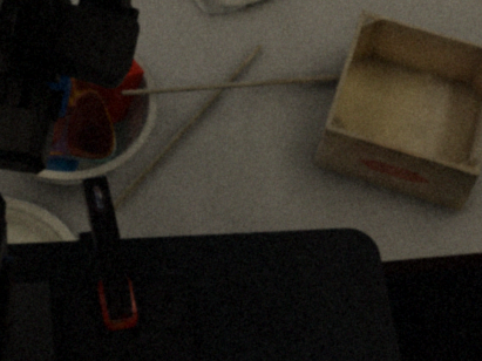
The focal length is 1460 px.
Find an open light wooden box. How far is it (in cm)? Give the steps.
Position in the image: (411, 89)
Edges: (390, 188), (439, 31)
Apparent size = √((439 − 390)² + (188 − 31)²) = 164 px
Actual size ≈ 14.5 cm
Distance = focal length × actual size ÷ apparent size = 1460 × 14.5 ÷ 164 = 129.1 cm
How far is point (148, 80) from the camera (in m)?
1.246
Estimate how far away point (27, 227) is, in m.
1.222
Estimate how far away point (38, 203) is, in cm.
124.4
